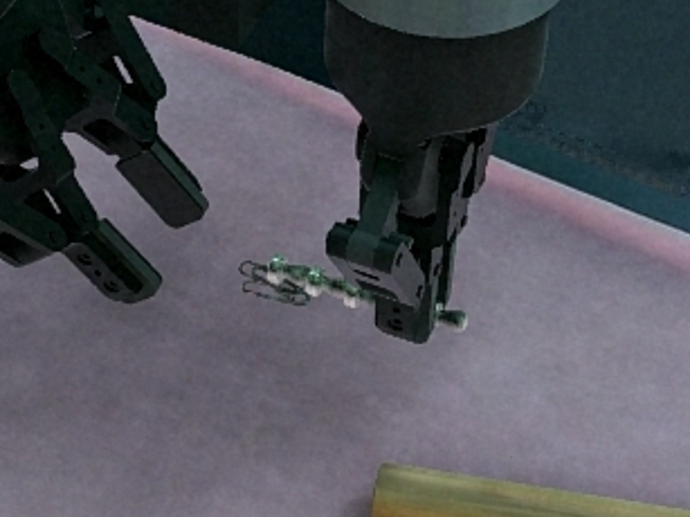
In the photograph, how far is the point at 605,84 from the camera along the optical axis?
1.164 meters

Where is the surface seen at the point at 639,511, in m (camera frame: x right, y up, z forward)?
(0.108, -0.093, 0.791)

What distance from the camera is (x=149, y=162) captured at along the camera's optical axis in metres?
0.881

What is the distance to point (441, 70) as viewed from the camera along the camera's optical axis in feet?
2.277

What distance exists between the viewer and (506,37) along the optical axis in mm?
692

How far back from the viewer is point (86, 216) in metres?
0.840

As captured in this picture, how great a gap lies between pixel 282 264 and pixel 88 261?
78 mm

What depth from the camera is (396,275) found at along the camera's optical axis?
73.3 cm

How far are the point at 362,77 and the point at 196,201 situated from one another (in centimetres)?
19.5

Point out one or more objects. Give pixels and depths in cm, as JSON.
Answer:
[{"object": "beaded rod", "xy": [331, 286], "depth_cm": 83.5}]

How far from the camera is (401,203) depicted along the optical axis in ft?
2.460

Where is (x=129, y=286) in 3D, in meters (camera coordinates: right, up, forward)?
(-0.085, -0.011, 0.855)

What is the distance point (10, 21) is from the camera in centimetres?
84.1
